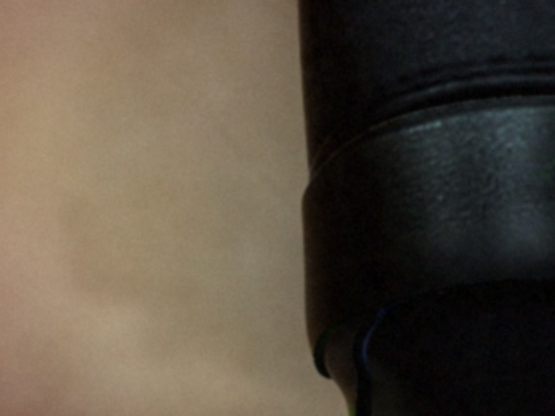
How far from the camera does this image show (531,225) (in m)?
0.099

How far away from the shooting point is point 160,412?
248 mm

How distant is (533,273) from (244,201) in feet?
0.426

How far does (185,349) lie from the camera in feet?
0.785

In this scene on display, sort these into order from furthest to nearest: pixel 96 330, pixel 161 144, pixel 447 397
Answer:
pixel 96 330 → pixel 161 144 → pixel 447 397

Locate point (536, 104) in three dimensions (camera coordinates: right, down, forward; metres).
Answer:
(0.030, -0.012, 0.102)

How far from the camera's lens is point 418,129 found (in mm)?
107

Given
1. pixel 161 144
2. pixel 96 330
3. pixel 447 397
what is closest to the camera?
pixel 447 397

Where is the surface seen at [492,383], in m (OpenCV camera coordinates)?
(0.023, 0.019, 0.097)

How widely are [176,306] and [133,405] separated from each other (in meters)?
0.034

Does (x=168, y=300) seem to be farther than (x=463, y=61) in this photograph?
Yes

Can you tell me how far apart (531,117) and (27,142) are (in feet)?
0.504

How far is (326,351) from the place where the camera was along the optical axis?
0.417ft

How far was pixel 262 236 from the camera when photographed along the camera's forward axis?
0.224 metres

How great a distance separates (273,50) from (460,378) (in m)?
0.122

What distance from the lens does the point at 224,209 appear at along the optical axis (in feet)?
0.732

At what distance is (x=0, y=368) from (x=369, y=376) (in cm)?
16.1

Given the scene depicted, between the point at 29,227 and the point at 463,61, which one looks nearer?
the point at 463,61

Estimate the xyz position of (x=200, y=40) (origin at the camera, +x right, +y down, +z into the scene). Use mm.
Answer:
(-18, -38, 209)

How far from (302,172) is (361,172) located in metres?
0.104

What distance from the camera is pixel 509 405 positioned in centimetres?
9.5

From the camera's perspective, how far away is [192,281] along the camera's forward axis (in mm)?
232

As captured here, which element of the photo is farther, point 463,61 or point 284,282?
point 284,282
